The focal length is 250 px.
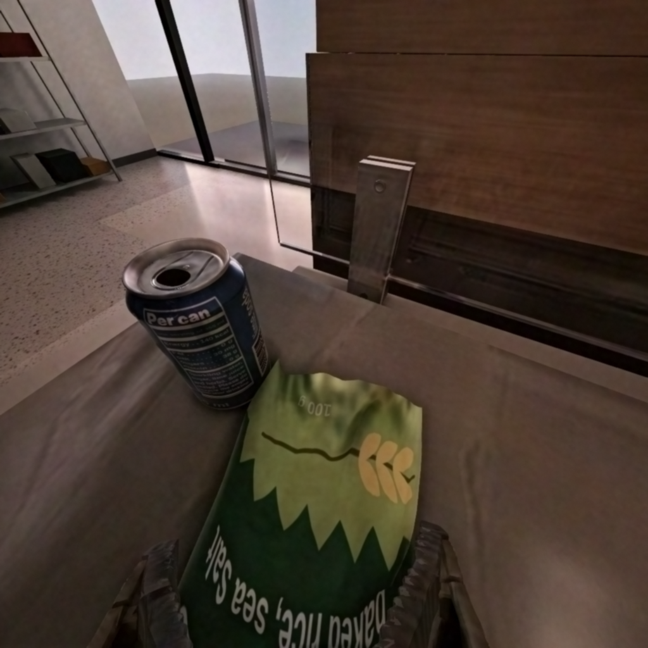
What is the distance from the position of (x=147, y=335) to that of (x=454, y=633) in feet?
0.99

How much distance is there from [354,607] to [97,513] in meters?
0.17

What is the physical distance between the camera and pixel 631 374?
320mm

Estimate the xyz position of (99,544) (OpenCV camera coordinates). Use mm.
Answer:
(-135, 132, 148)

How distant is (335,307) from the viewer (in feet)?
0.93

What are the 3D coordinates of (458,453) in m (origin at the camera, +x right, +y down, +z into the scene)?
(0.099, 0.095, 0.182)

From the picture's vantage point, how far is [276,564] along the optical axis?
3.91 inches

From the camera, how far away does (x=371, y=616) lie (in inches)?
3.83

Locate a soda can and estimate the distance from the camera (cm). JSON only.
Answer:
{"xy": [211, 307], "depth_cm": 12.9}

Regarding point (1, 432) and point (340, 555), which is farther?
point (1, 432)

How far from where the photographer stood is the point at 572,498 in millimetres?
164

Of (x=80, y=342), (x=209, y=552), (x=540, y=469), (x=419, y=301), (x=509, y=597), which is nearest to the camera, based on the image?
(x=209, y=552)

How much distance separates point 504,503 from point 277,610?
0.503ft

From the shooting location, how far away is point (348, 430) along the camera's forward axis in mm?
132

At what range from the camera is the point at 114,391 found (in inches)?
8.41

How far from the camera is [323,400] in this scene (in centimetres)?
14.2

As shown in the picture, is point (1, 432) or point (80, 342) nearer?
point (1, 432)

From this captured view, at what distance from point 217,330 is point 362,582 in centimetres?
13.2
